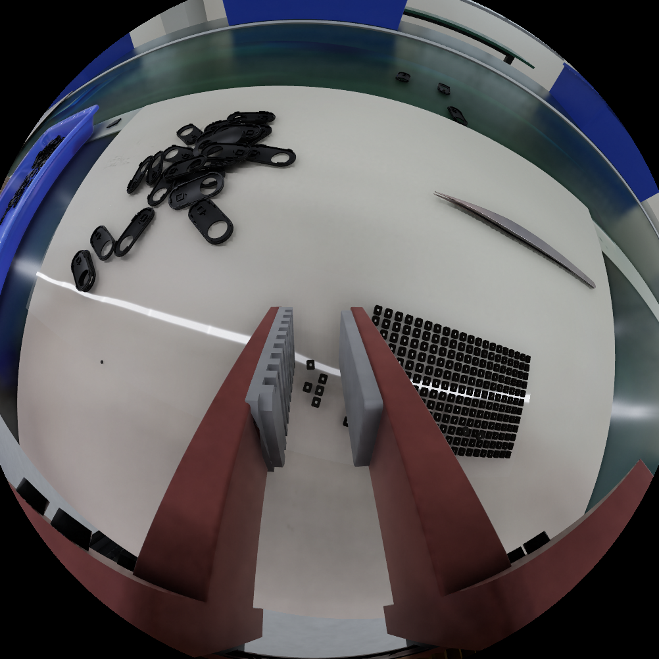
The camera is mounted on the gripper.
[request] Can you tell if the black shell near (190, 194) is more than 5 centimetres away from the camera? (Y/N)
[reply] Y
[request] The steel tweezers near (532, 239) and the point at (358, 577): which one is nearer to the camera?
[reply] The point at (358, 577)
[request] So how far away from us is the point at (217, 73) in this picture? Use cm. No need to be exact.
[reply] Approximately 14 centimetres
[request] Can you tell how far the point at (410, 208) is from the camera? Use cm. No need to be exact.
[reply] Approximately 11 centimetres
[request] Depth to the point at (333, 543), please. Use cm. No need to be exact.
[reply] Approximately 8 centimetres
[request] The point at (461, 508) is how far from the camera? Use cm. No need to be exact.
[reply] Approximately 2 centimetres
